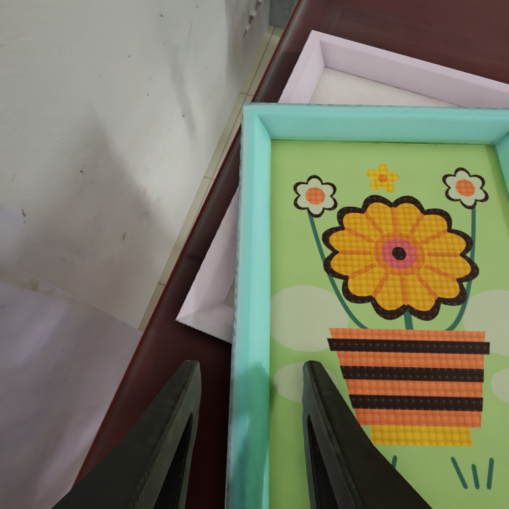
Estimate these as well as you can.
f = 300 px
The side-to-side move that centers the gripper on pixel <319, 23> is 41mm to the right.
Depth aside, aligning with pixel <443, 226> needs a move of 84mm to the right and 27mm up.
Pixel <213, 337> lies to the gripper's left.
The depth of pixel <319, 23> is 198mm.
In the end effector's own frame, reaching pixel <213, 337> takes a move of 18mm to the left, 16mm down and 30mm forward.
